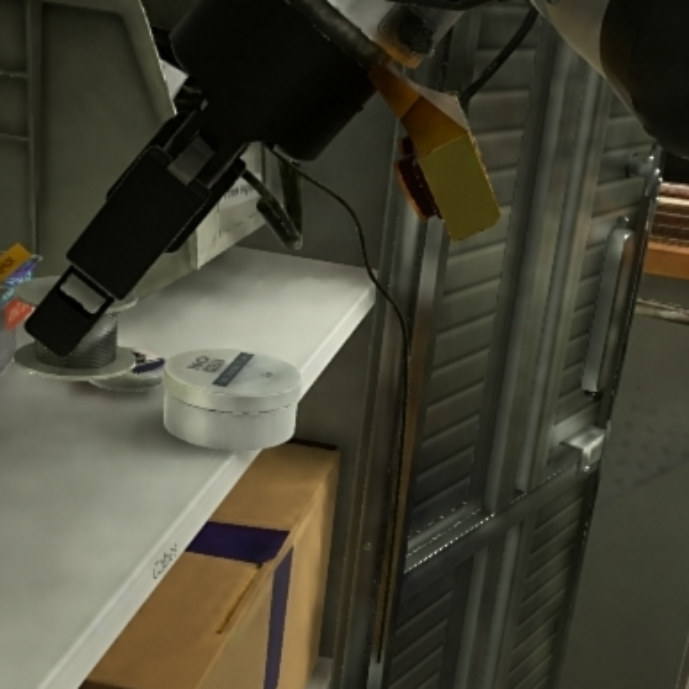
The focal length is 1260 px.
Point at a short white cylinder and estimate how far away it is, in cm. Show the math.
Position in the image: (196, 426)
Opposite edges: (163, 418), (293, 427)
Size in the image = sqrt((293 - 163)**2 + (427 - 418)**2) = 130 px
Physical size ~ 5.9 cm
Depth = focal length * physical size / size in the image = 1260 * 5.9 / 130 = 57.2 cm
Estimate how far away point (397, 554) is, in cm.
94.0
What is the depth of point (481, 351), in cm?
99.2
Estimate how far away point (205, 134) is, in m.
0.481
